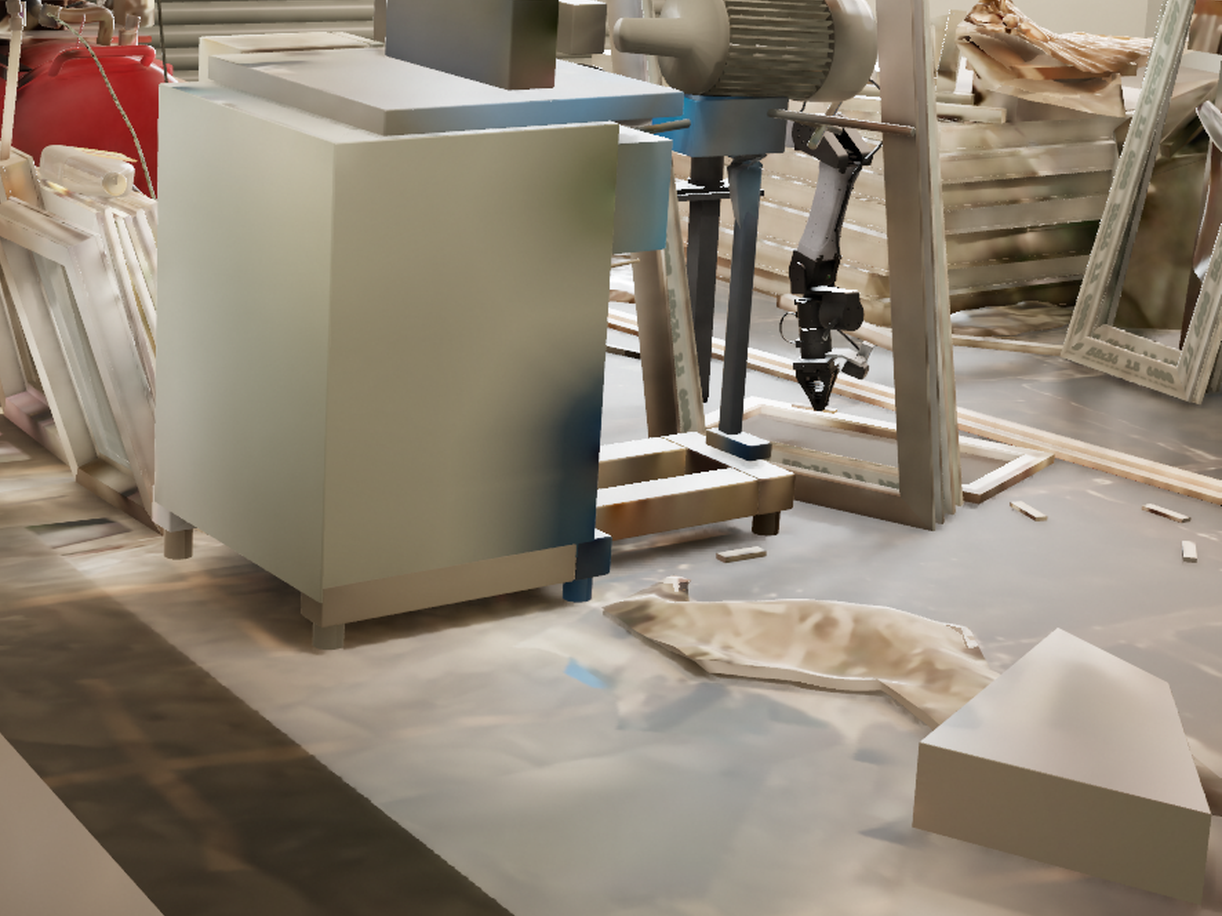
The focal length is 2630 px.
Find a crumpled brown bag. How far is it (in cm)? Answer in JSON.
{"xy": [1044, 82], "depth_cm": 565.5}
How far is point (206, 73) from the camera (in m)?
3.97
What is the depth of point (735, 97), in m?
4.07
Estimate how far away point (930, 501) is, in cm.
425.3
